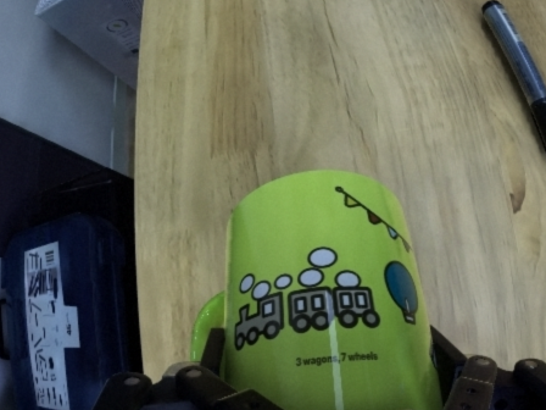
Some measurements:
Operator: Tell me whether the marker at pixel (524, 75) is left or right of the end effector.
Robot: right
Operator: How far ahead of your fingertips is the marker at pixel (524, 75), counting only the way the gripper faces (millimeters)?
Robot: 58 mm
